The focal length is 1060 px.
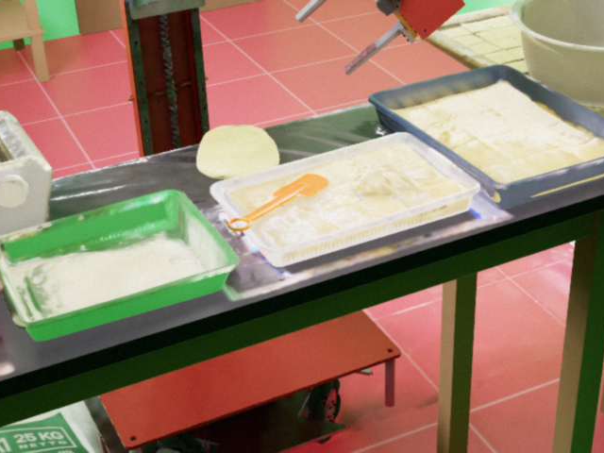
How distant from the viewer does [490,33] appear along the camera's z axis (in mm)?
1871

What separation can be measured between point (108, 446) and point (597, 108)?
1123 mm

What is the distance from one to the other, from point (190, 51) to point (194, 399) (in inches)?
26.02

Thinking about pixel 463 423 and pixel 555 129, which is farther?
pixel 463 423

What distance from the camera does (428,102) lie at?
1.626 m

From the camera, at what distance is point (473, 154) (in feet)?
4.801

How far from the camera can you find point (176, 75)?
2053mm

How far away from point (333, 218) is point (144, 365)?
29.5 cm

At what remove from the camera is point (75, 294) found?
4.009 ft

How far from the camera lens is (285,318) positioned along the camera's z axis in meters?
1.283

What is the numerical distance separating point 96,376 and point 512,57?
3.083 feet

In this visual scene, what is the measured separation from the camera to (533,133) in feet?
4.995

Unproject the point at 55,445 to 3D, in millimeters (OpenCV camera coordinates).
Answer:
(-464, 413, 1988)

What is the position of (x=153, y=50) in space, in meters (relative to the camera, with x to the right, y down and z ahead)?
(-0.282, -0.334, 2.008)

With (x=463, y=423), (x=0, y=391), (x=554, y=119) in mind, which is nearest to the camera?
(x=0, y=391)

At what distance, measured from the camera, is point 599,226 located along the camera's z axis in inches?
56.96

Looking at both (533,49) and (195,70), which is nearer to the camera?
(533,49)
